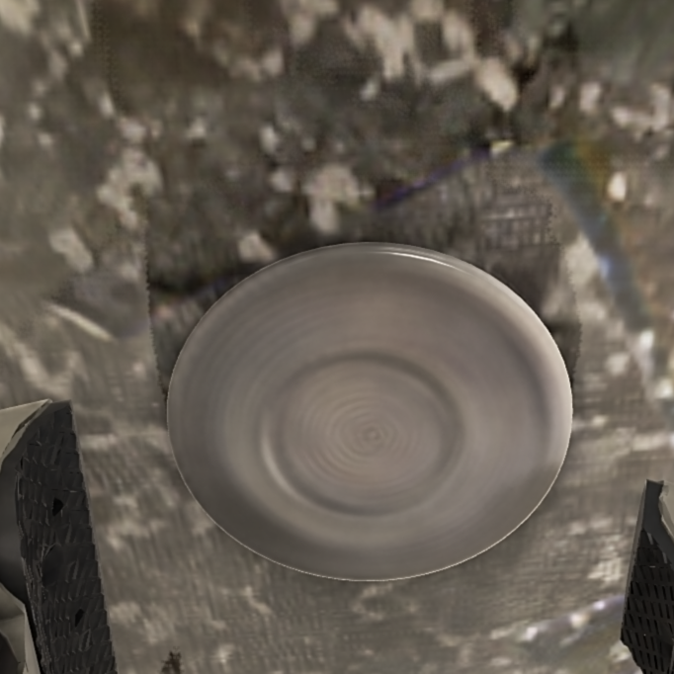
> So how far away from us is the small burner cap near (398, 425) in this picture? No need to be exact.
~5 in
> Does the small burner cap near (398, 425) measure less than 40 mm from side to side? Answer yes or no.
no
